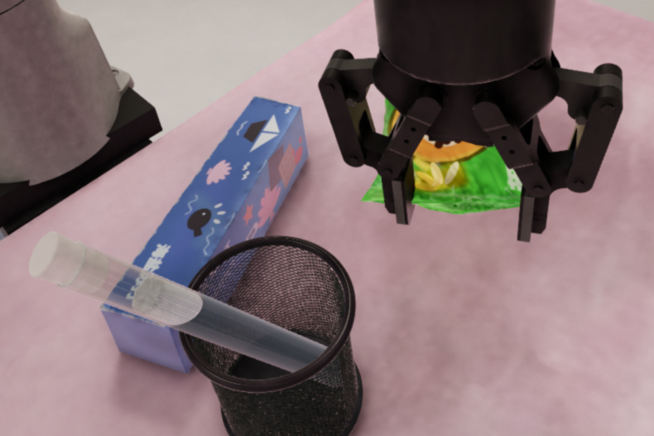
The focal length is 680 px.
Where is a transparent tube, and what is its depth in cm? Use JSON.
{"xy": [93, 274], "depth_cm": 28.6}
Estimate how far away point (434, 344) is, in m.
0.419
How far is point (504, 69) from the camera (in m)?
0.268
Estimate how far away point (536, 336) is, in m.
0.414
